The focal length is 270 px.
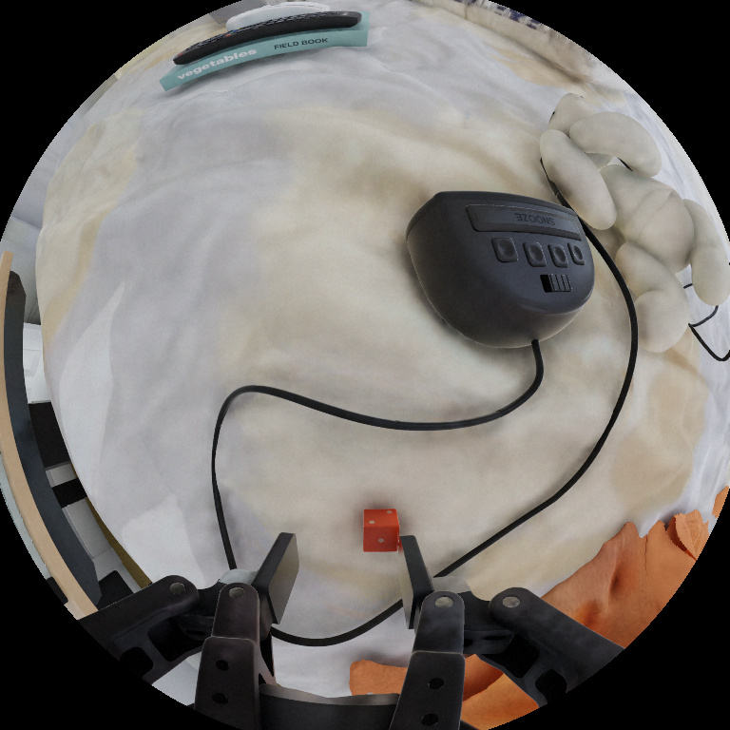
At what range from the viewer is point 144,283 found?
112mm

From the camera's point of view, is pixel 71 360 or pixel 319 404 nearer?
pixel 319 404

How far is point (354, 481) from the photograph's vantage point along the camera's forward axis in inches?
4.53

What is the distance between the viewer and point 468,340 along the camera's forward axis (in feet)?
0.39

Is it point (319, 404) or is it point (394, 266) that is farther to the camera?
point (394, 266)

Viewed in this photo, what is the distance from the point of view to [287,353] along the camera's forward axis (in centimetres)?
11.3

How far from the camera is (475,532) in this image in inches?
4.62

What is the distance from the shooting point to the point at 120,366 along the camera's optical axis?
0.12m

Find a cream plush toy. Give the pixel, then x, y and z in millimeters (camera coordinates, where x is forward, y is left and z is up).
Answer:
[573,169], at (90, -122, 114)

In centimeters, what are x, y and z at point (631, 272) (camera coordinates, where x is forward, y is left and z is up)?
(10.3, -17.6, 6.1)

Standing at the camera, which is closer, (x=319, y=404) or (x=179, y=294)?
(x=319, y=404)

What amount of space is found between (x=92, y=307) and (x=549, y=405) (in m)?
0.30

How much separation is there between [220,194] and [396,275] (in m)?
0.11

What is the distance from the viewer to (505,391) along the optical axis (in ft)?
0.36

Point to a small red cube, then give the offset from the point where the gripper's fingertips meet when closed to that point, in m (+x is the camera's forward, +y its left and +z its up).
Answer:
[378,521], offset (0.008, -0.014, 0.011)

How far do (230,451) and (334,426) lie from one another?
2.24 inches

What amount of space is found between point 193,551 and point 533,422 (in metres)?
0.21

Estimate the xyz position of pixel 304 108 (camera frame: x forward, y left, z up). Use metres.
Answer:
(0.117, 0.041, 0.175)

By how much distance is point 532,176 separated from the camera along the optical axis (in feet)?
0.39
